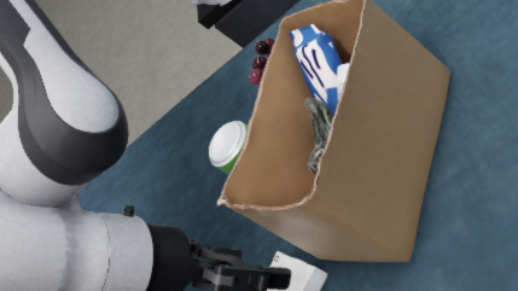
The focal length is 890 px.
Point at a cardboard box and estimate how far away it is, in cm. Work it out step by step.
Position in the image: (380, 135)
Edge pixels: (306, 250), (389, 15)
Size in pixels = sqrt((389 - 306)^2 + (250 - 15)^2) = 249 px
Actual size ≈ 26.1 cm
Depth = focal length * actual size / size in pixels = 890 * 26.1 / 249 = 93.3 cm
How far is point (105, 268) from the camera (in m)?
0.807
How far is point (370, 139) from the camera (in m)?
0.880
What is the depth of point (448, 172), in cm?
92.4
